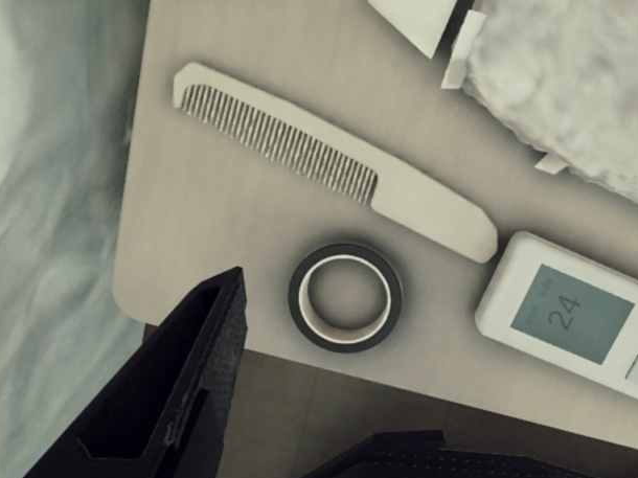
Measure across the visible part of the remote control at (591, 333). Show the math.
True size ≈ 5.1 cm
Edge pixels: (575, 372), (617, 271)
Apparent size = sqrt((617 - 575)^2 + (372 - 271)^2) = 109 px
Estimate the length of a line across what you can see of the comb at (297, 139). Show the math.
True size ≈ 16.2 cm
Edge pixels: (174, 78), (497, 239)
Apparent size = sqrt((497 - 174)^2 + (239 - 78)^2) = 361 px
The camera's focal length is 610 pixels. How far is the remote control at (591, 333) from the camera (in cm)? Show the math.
Distance from the camera = focal length * true size / apparent size = 610 * 5.1 / 109 = 28.5 cm
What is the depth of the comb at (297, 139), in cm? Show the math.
Distance from the camera = focal length * true size / apparent size = 610 * 16.2 / 361 = 27.4 cm
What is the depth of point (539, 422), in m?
0.319
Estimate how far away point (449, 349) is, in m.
0.308
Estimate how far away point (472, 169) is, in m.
0.284
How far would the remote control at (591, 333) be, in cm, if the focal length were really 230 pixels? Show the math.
Distance from the camera = focal length * true size / apparent size = 230 * 5.1 / 109 = 10.8 cm
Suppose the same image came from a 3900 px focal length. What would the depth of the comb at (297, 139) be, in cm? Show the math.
Distance from the camera = focal length * true size / apparent size = 3900 * 16.2 / 361 = 175.0 cm
